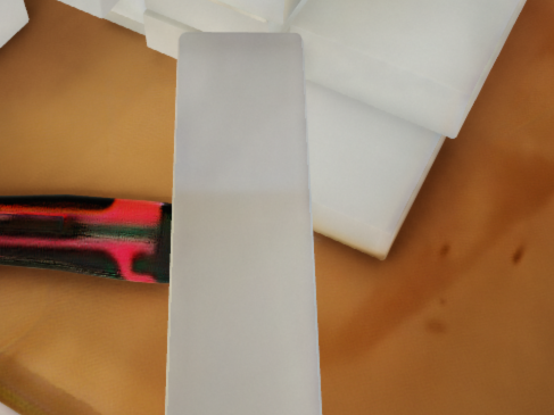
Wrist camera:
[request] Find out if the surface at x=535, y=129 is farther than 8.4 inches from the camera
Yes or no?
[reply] yes
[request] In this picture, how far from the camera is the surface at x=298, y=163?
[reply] roughly 6.9 inches
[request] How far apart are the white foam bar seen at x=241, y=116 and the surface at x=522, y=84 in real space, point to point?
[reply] roughly 12.4 inches
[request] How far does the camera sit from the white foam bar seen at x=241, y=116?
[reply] roughly 7.0 inches
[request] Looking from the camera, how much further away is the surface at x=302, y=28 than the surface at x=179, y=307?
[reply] roughly 9.1 inches
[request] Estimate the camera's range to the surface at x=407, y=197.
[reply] roughly 14.8 inches
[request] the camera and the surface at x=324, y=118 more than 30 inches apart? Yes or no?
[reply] no
